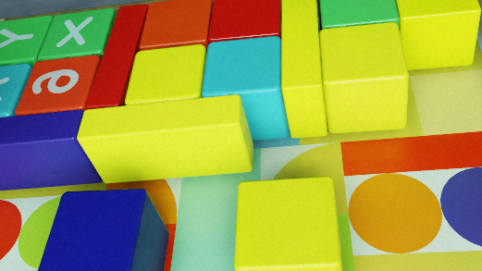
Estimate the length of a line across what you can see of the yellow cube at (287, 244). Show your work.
Real size ≈ 2.9 cm
Edges: (235, 248), (340, 241)
Size in pixels = √((340 - 235)² + (248 - 241)²) = 105 px
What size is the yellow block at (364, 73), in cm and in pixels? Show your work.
Real size ≈ 4.0 cm
Edges: (361, 25), (369, 131)
Size in pixels = √((369 - 361)² + (131 - 25)²) = 106 px
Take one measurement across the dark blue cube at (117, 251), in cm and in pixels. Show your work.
Real size ≈ 4.1 cm
Edges: (43, 251), (166, 251)
Size in pixels = 166 - 43 = 123 px
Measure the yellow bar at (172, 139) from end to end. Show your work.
Real size ≈ 6.0 cm
Edges: (83, 149), (249, 132)
Size in pixels = √((249 - 83)² + (149 - 132)²) = 167 px
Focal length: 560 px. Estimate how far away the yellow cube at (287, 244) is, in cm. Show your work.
Depth = focal length × real size / size in pixels = 560 × 2.9 / 105 = 15.5 cm
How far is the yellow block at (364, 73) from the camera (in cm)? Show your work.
Depth = focal length × real size / size in pixels = 560 × 4.0 / 106 = 21.1 cm
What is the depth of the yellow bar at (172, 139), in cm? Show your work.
Depth = focal length × real size / size in pixels = 560 × 6.0 / 167 = 20.1 cm
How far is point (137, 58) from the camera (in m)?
0.22
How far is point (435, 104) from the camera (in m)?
0.22
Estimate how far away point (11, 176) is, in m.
0.22
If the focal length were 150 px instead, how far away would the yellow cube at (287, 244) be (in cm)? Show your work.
Depth = focal length × real size / size in pixels = 150 × 2.9 / 105 = 4.1 cm
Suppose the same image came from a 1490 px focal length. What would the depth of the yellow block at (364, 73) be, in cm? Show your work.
Depth = focal length × real size / size in pixels = 1490 × 4.0 / 106 = 56.2 cm
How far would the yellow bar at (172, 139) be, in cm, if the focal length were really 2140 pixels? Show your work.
Depth = focal length × real size / size in pixels = 2140 × 6.0 / 167 = 76.9 cm
